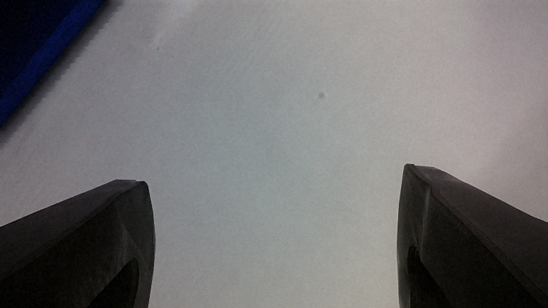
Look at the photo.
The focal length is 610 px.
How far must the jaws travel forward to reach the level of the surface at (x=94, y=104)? 171 millimeters
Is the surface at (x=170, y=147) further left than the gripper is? yep
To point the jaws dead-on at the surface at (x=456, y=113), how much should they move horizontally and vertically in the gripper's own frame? 57 millimeters to the right, 19 millimeters down
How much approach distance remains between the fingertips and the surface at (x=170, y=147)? 130 millimeters
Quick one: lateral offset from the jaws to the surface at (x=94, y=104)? 79 millimeters to the left
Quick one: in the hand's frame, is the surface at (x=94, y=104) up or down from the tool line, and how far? 56 millimeters down
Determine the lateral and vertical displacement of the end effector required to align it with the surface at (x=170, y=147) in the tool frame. 39 millimeters to the left, 57 millimeters down
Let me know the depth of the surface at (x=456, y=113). 180 millimeters
